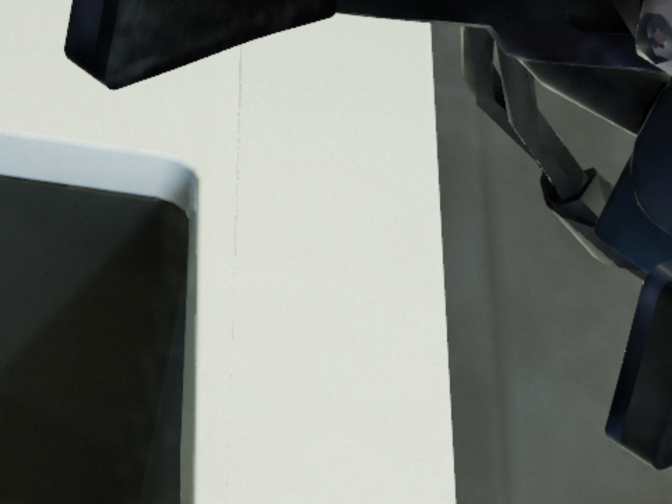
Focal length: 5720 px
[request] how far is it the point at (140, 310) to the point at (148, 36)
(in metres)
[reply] 1.41
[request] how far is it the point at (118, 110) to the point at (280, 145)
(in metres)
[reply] 0.06
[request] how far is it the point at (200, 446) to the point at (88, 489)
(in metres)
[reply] 0.23
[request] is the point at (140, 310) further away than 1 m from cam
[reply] Yep
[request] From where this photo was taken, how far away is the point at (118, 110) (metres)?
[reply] 2.02
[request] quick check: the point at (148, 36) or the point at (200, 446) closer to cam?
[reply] point at (148, 36)
